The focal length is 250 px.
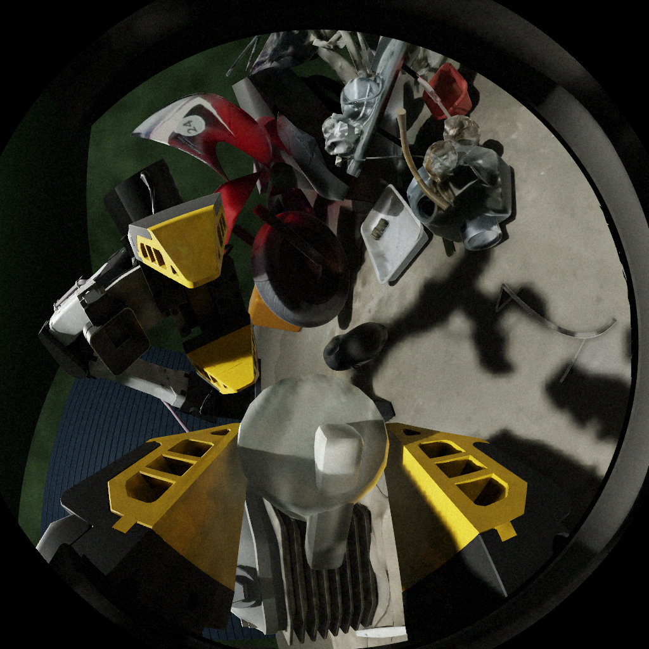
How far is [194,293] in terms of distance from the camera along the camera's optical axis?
7.03 inches

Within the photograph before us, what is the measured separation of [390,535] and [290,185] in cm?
119.1

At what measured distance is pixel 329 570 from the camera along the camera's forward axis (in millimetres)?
130

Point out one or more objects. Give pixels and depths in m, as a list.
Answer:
- thin curved strip (523,305): 0.341 m
- white tray (403,227): 0.726 m
- dark grey shoe (353,343): 0.758 m

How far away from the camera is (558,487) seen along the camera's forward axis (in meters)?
0.028

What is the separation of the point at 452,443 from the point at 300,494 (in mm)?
46

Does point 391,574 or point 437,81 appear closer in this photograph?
point 391,574

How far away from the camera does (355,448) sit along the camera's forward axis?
0.060 meters

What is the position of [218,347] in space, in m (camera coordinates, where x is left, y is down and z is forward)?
(0.080, 0.018, 0.179)

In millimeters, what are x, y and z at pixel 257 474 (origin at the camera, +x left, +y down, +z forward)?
(19, 42, 61)

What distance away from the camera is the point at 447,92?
51.4cm

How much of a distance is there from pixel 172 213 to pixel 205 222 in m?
0.026

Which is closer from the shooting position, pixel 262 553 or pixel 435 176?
pixel 262 553

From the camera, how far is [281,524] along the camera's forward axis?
136mm

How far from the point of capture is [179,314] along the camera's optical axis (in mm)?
184

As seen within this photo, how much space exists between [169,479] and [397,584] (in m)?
0.182

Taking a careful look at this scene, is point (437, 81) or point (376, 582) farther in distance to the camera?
point (437, 81)

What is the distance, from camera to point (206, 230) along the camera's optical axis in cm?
10.2
